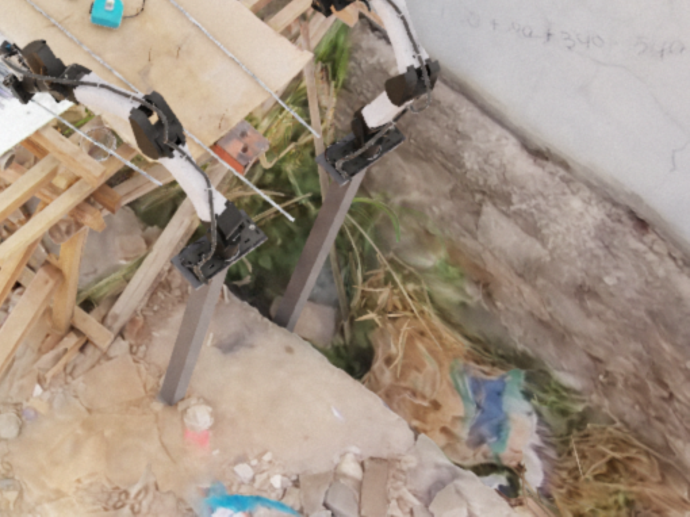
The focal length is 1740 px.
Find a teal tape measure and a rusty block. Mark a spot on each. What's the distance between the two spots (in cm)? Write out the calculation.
Teal tape measure: at (110, 10), depth ≈ 431.9 cm
Rusty block: at (238, 141), depth ≈ 424.3 cm
Gap across the image ≈ 45.7 cm
Depth gap = 431.9 − 424.3 = 7.6 cm
Total distance = √(gap across the image² + depth gap²) = √(45.7² + 7.6²) = 46.3 cm
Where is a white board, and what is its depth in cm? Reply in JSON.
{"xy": [19, 123], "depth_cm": 417.9}
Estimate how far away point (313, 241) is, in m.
4.735
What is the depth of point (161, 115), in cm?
380.2
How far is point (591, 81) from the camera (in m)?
4.692
